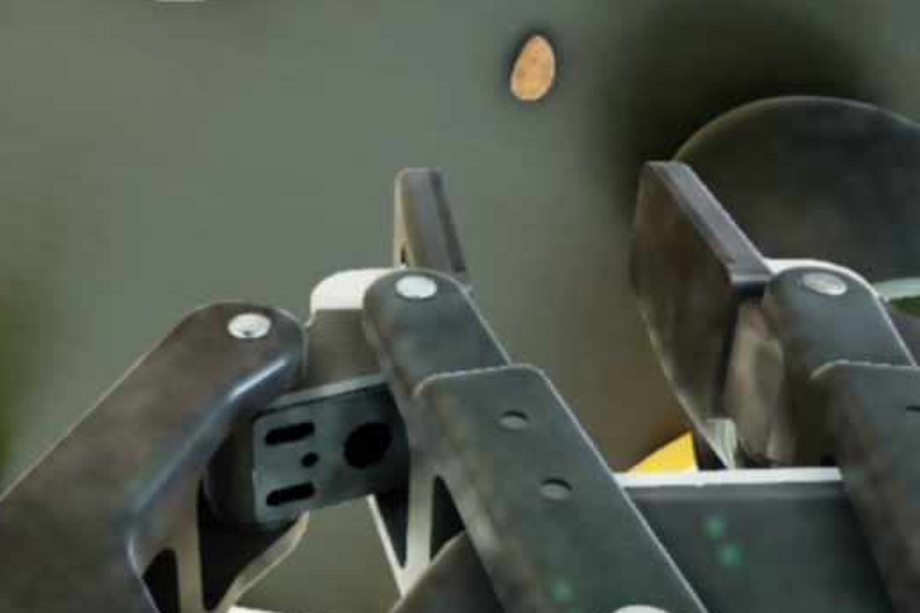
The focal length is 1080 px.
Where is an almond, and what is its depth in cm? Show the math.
Pixel: (524, 86)
Edges: (524, 99), (544, 39)
Apparent size = sqrt((544 - 524)^2 + (99 - 39)^2) = 63 px
Real size: about 2.0 cm
Depth = focal length * real size / apparent size = 1080 * 2.0 / 63 = 34.3 cm
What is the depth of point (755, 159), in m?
0.305
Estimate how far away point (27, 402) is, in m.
0.441
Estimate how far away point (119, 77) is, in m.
0.357
